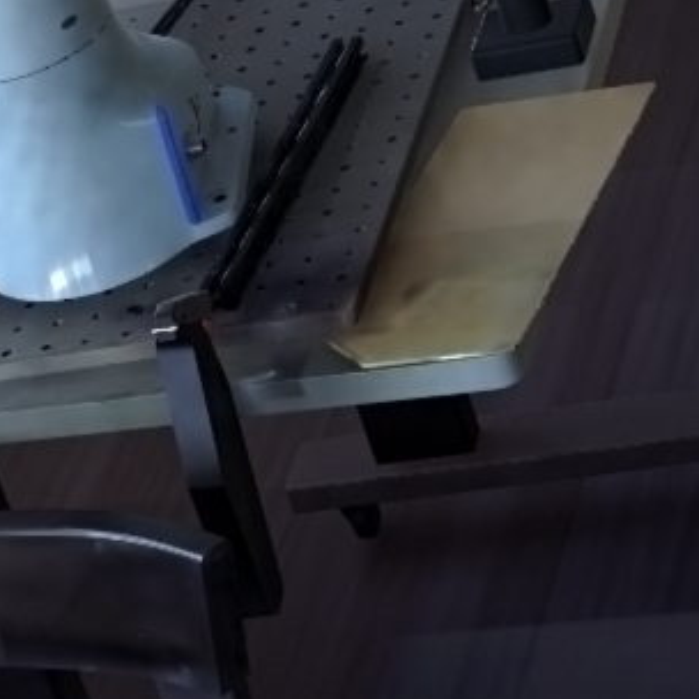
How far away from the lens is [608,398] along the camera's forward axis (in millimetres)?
3697

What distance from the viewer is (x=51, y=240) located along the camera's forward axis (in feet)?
7.388

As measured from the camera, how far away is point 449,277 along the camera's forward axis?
2216 millimetres

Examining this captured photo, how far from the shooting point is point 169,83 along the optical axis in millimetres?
2286

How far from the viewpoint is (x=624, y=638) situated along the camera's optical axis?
11.064 ft

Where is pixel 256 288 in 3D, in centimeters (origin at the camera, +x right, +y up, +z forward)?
(-5.4, 3.5, 223.9)

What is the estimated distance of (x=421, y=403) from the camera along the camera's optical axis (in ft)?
11.460

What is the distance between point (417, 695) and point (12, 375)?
47.00 inches

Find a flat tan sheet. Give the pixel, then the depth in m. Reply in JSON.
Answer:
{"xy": [484, 226], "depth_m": 2.254}

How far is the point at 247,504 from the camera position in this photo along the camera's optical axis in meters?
2.192

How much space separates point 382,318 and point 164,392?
132 mm

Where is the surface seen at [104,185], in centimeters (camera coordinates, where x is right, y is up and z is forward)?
(-14.2, 9.5, 224.2)

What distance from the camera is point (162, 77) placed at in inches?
89.85
